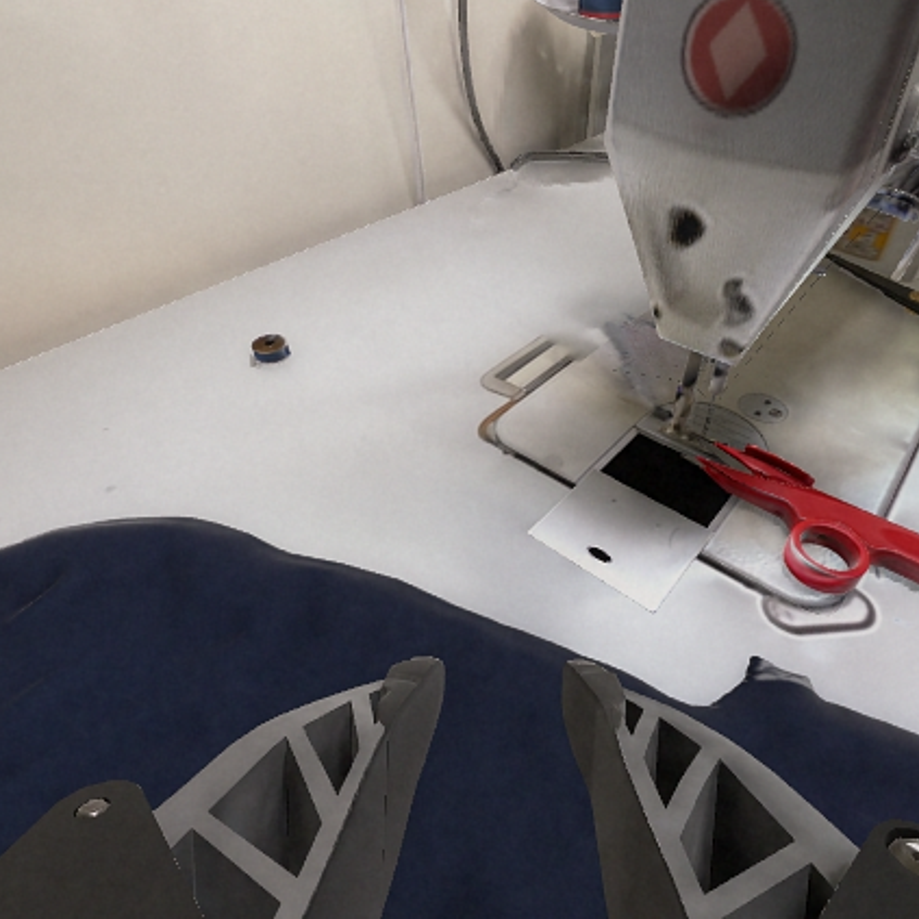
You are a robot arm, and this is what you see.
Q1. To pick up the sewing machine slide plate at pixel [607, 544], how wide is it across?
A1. Approx. 6.2 cm

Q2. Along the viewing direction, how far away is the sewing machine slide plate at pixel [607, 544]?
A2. Approx. 26.1 cm

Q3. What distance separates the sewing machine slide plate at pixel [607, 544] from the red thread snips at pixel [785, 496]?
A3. Approx. 8.2 cm

